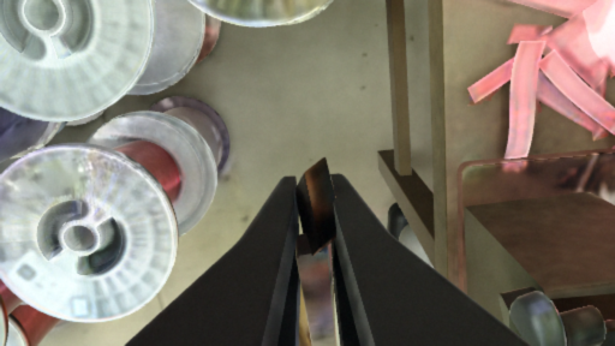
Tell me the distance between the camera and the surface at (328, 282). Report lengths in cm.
10.4 cm
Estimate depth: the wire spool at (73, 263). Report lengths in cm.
53.4 cm
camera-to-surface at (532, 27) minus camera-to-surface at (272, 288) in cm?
22.3 cm
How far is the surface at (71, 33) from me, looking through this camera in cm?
47.3 cm
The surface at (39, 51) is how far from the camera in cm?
46.5 cm
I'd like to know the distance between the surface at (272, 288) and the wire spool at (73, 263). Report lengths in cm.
53.8 cm
